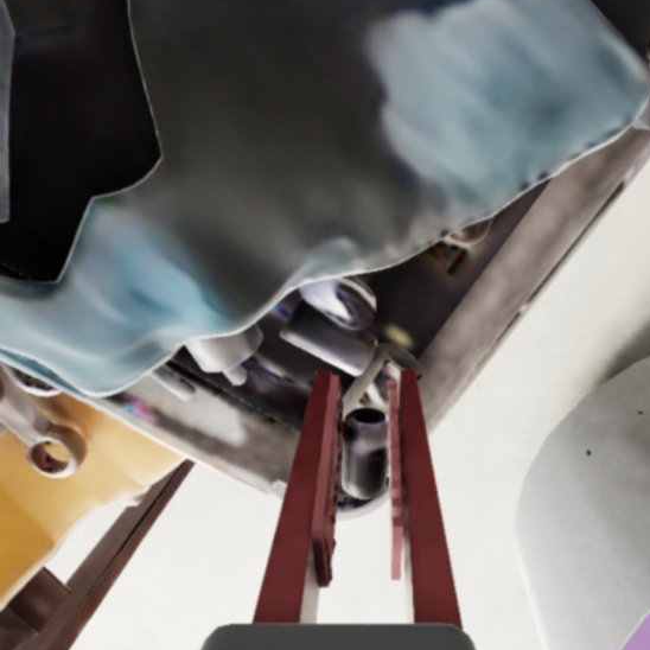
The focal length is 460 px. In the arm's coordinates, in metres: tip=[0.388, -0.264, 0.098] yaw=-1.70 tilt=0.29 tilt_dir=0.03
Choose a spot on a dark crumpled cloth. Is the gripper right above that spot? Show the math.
Dark crumpled cloth: at (294, 46)
Going straight down, the gripper lands at: (379, 317)
Error right in the picture ~ -0.026 m
Error up in the picture ~ 0.098 m
Picture right, in the arm's axes = (cos(yaw), sin(yaw)) = (cos(-1.70), sin(-1.70)) = (-0.129, -0.992)
Picture up, in the arm's axes = (-sin(yaw), cos(yaw)) = (0.992, -0.129)
Move = error right * picture right + error up * picture up = -0.026 * (-0.129, -0.992) + 0.098 * (0.992, -0.129) = (0.101, 0.013) m
New position = tip + move = (0.388, -0.264) + (0.101, 0.013) = (0.489, -0.251) m
Length of the move = sqrt(0.101**2 + 0.013**2) = 0.102 m
Lined up (within 0.02 m)? 0.102 >= 0.02, so no
